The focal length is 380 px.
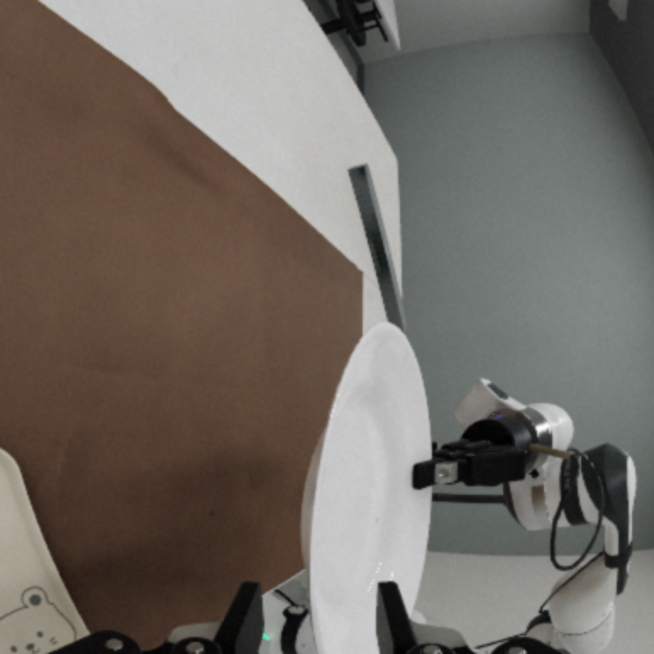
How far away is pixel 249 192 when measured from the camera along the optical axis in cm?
65.5

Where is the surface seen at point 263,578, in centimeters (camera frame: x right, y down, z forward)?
(-12.1, 46.8, 59.4)

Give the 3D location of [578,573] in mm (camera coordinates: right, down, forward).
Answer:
(380, 370, 397)

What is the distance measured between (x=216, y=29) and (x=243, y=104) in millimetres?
172

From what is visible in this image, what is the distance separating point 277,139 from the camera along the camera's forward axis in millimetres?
748

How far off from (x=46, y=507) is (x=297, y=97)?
3.172 feet

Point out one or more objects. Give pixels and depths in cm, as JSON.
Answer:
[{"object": "white plate", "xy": [382, 400], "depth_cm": 25.6}, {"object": "dark grey bar", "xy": [373, 219], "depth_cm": 117.4}]

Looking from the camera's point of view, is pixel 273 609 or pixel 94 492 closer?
pixel 94 492

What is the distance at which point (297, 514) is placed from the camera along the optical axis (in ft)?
2.377

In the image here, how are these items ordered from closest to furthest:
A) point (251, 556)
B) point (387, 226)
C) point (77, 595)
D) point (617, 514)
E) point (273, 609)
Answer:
point (77, 595) → point (617, 514) → point (251, 556) → point (273, 609) → point (387, 226)

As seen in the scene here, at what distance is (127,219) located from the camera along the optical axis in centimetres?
41.8

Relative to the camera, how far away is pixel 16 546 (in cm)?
22.8

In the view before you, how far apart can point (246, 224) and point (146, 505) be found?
0.478 metres

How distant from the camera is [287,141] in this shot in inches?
30.98

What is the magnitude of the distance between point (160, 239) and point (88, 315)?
15.1 centimetres

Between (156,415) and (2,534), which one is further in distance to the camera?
(156,415)

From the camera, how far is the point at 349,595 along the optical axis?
0.639 ft

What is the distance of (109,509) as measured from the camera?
0.356 metres
